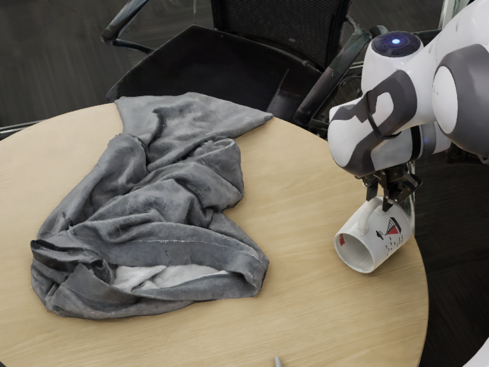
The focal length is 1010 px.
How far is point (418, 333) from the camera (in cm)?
163.8
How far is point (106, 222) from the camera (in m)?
1.70
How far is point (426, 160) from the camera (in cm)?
305.0
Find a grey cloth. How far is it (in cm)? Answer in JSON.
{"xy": [120, 224], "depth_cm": 169.3}
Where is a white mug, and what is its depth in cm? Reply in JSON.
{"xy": [373, 230], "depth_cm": 167.5}
